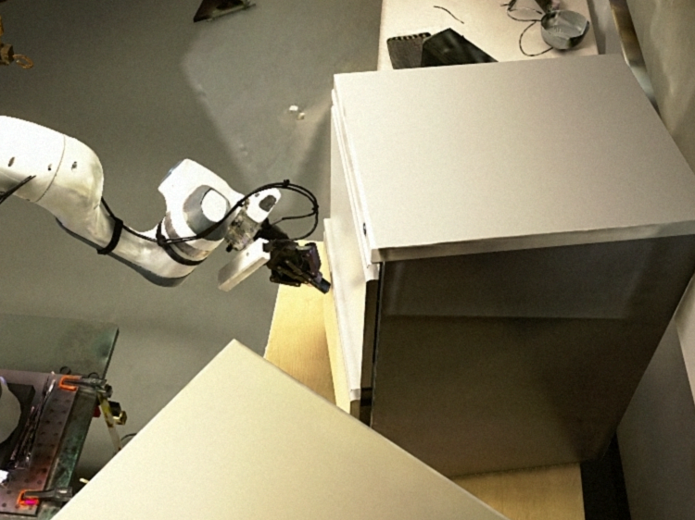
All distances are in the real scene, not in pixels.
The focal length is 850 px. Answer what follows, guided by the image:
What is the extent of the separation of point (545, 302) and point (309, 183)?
7.420 ft

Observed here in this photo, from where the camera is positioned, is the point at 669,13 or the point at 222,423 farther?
the point at 669,13

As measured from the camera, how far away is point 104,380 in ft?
5.67

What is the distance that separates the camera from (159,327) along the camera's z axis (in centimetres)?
294.5

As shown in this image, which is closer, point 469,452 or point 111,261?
point 469,452

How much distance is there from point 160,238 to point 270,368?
0.56 meters

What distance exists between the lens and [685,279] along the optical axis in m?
1.25

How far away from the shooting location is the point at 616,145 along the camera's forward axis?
1248mm

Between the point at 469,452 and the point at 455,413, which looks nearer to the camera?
the point at 455,413

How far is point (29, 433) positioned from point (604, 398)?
1.09 meters

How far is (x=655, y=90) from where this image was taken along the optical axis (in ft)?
7.77

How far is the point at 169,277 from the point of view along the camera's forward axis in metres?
1.40

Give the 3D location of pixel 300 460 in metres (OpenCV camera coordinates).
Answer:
(-0.044, 0.188, 0.804)

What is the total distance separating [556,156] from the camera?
1.23m

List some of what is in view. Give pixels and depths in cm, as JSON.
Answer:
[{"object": "cabinet", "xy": [456, 248], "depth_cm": 112.9}, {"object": "bowl", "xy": [563, 27], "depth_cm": 294.0}]

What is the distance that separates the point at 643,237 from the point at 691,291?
0.485ft

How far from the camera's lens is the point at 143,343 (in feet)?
9.51

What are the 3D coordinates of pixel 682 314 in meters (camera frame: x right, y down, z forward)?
(0.495, 0.080, 1.281)
